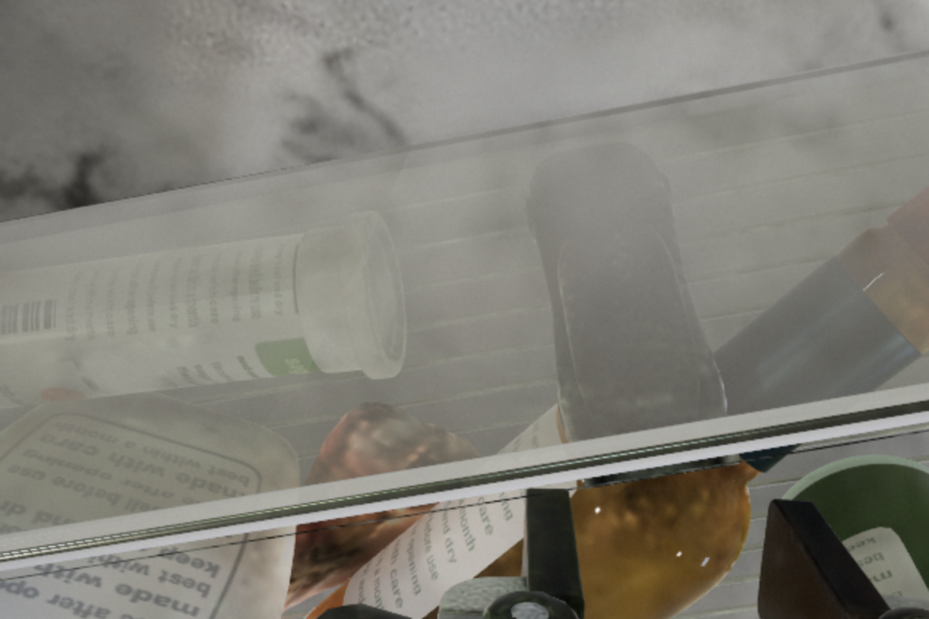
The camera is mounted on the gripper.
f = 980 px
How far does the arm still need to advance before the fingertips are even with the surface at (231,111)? 6.3 centimeters
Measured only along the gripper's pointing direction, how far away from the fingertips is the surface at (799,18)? 5.5 centimeters
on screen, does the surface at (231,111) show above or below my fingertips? above
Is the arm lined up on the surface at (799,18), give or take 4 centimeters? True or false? false
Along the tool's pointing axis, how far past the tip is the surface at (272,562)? 2.6 centimeters
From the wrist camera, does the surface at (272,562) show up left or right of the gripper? left
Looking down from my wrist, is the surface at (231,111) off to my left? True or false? true
